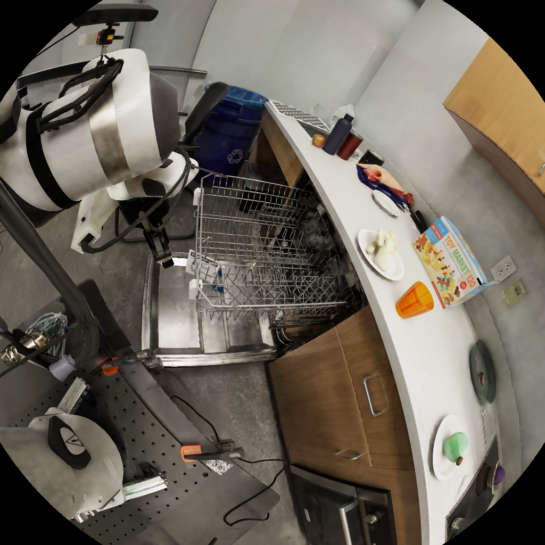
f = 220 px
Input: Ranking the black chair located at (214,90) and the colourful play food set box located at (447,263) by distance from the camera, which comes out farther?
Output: the black chair
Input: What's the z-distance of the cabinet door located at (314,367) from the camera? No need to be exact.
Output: 0.71 meters
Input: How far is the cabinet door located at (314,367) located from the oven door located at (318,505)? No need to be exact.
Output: 0.64 meters
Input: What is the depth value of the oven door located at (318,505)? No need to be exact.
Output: 0.52 meters
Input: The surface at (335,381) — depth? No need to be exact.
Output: 0.60 meters
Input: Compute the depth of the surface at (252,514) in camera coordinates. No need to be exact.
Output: 0.23 meters
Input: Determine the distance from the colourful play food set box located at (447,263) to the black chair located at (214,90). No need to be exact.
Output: 1.34 meters
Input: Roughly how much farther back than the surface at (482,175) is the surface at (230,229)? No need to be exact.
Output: 1.05 meters
